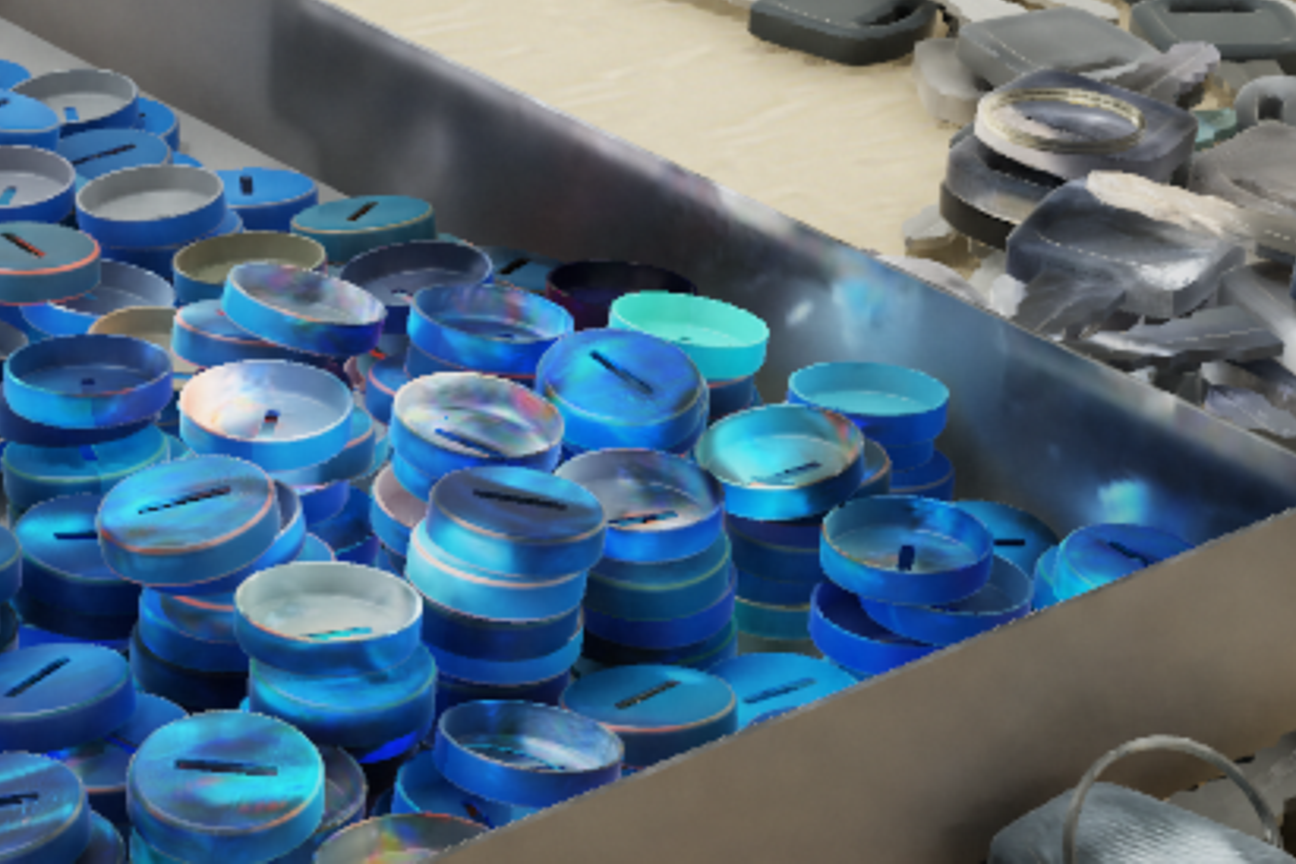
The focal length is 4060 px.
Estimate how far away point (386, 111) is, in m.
0.524
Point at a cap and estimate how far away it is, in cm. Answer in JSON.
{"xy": [285, 597], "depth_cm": 39.5}
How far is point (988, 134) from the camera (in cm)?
52.5
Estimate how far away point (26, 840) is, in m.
0.361
